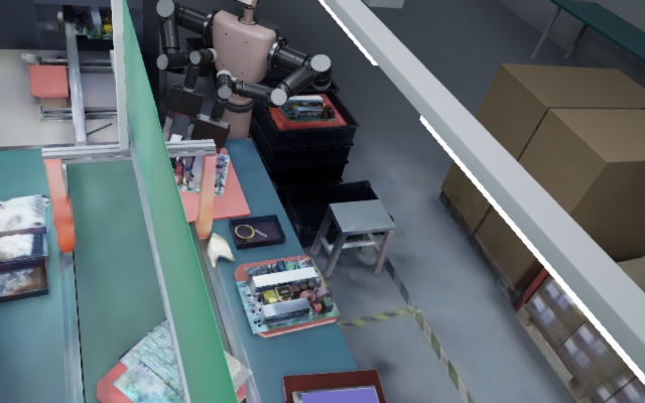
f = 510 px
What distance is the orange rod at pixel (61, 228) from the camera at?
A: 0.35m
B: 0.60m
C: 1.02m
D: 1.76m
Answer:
D
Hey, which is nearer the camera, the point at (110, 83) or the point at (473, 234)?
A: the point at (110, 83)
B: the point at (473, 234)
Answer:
A
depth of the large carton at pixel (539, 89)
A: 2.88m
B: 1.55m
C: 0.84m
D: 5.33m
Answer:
A
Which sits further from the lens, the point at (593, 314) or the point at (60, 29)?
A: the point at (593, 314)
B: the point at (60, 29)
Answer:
B
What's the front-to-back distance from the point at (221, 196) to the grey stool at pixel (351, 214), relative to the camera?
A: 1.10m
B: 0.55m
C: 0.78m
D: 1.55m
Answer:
B
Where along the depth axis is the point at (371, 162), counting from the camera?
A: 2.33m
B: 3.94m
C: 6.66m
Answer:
B
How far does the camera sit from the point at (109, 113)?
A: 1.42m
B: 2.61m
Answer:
B
